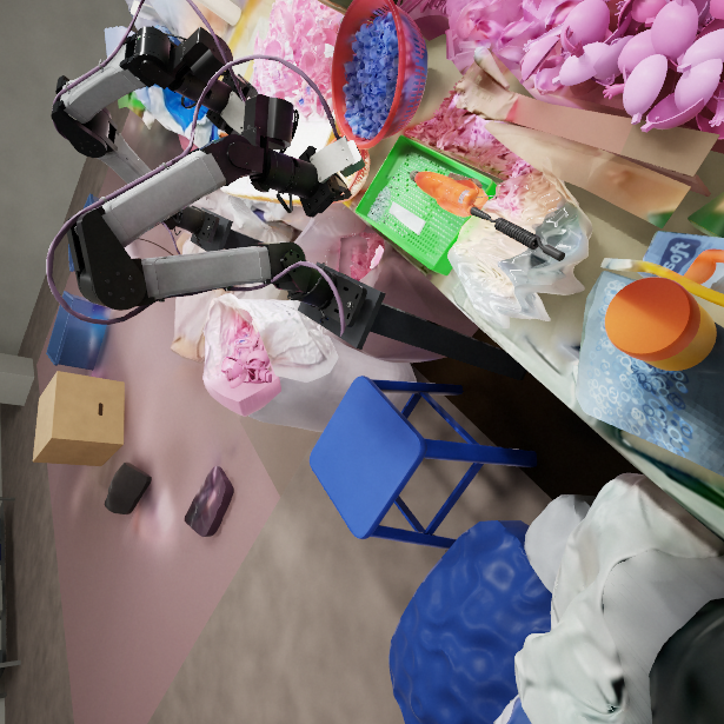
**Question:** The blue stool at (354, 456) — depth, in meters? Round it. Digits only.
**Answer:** 1.19

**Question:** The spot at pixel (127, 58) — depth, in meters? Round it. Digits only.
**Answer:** 0.91

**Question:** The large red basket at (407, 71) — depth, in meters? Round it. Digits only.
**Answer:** 0.79

